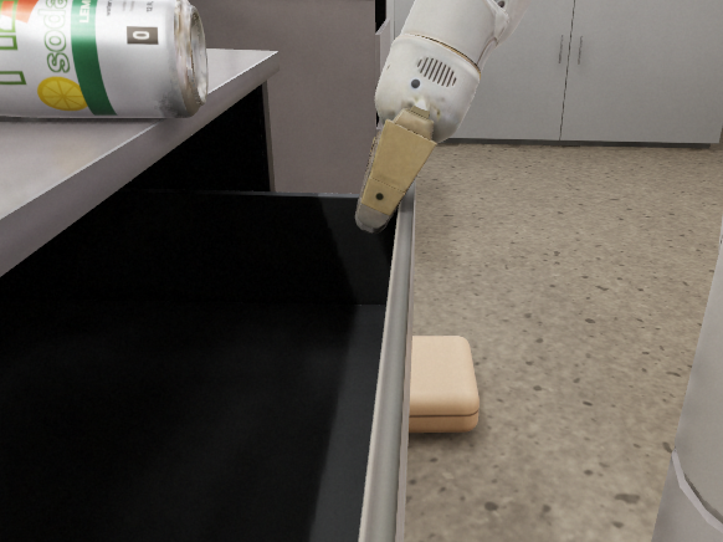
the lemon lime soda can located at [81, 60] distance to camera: 33.1 cm
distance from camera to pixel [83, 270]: 69.2 cm
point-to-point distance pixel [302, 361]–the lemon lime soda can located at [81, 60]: 32.4 cm
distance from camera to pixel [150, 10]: 33.2 cm
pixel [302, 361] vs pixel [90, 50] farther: pixel [302, 361]
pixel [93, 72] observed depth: 33.4 cm
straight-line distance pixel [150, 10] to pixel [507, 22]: 33.8 cm
